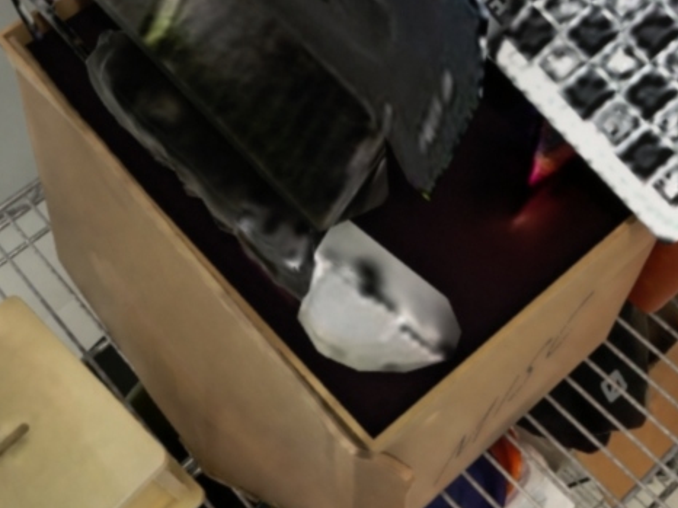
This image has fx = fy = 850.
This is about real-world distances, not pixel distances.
The direct distance between the spot at (169,44) and the spot at (294,454) works out to 8.7 in.
The direct distance between the spot at (637,32) and the spot at (153,248) works out to 10.4 in.
The direct distance between the spot at (223,175) and the spot at (357,8) works out to 3.8 in.
The depth of the spot at (223,175) is 15.4 in.
When the spot at (431,230) and the spot at (357,8) are compared by distance to the camera, the closer is the spot at (357,8).
From the viewpoint of this photo, the spot at (637,32) is 15.4 in away.
In camera coordinates, the spot at (153,248) has a depth of 17.9 in.
The estimated depth of the spot at (169,44) from the camera is 15.9 in.
